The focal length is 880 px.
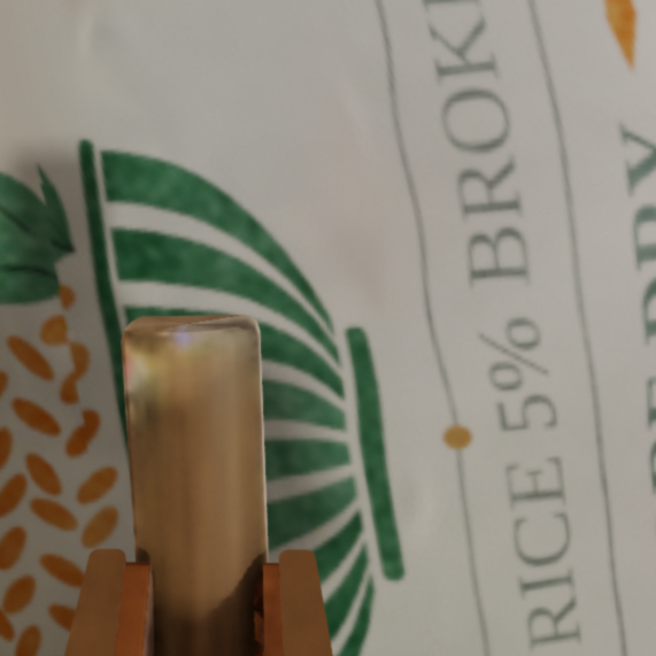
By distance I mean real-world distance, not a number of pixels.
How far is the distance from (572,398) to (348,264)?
5.4cm

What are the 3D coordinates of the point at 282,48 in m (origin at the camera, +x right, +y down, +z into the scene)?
(-0.009, -0.057, 0.174)

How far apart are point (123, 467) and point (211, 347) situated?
0.103m

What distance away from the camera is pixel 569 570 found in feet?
0.669

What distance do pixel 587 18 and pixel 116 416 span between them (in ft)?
0.417

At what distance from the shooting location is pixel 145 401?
0.102m

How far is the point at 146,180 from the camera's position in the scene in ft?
0.584

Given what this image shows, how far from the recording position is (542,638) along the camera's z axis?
207mm

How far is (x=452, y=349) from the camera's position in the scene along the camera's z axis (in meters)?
0.187

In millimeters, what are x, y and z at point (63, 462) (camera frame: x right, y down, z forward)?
(-59, 30, 194)

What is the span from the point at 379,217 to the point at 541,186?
0.033 m

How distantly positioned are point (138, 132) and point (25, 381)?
0.199 feet

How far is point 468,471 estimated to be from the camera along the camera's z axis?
7.64 inches

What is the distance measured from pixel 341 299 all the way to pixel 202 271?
0.030 metres

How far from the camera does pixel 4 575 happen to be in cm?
20.2

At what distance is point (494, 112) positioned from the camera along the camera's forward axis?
17.8 centimetres

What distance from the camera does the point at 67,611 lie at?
202 millimetres

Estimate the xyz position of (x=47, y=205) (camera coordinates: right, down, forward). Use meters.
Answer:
(-0.059, -0.026, 0.179)
